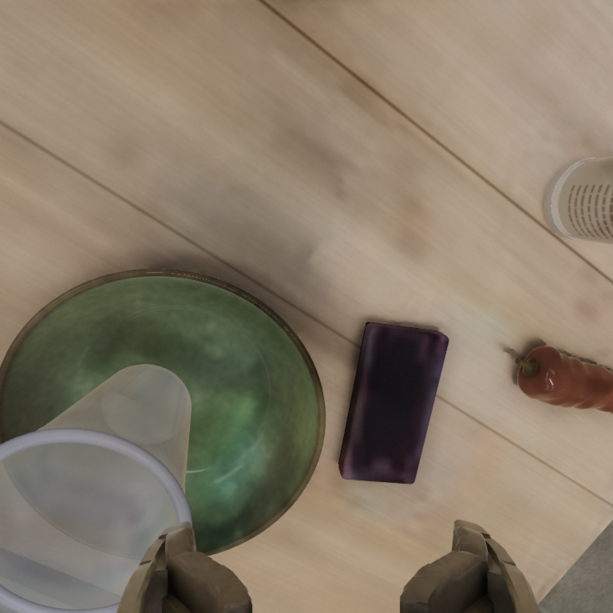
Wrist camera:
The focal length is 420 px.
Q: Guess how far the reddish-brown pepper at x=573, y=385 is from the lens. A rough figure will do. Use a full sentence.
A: From the viewpoint of this photo, the reddish-brown pepper at x=573, y=385 is 32 centimeters away.
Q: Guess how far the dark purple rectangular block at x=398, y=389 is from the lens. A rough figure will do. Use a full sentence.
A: From the viewpoint of this photo, the dark purple rectangular block at x=398, y=389 is 32 centimeters away.
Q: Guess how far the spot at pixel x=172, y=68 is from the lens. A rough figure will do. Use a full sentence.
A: From the viewpoint of this photo, the spot at pixel x=172, y=68 is 27 centimeters away.
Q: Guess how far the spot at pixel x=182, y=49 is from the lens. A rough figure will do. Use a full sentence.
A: From the viewpoint of this photo, the spot at pixel x=182, y=49 is 27 centimeters away.
